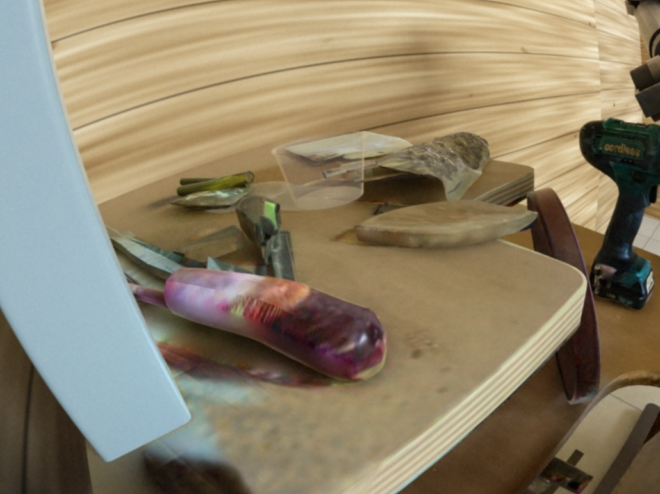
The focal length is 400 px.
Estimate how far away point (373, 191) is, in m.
0.303
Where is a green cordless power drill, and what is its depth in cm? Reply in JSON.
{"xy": [619, 279], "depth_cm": 37.0}
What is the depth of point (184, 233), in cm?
29.9
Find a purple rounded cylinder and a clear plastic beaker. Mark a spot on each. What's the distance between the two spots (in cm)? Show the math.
Purple rounded cylinder: at (335, 331), depth ≈ 12.1 cm
Clear plastic beaker: at (323, 185), depth ≈ 26.9 cm
Difference across the image ≈ 8.5 cm
Depth difference = 26.9 − 12.1 = 14.8 cm
Straight-line distance = √(difference across the image² + depth difference²) = √(8.5² + 14.8²) = 17.1 cm
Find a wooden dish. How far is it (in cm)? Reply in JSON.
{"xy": [432, 231], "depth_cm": 19.5}
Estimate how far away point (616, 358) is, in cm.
31.4
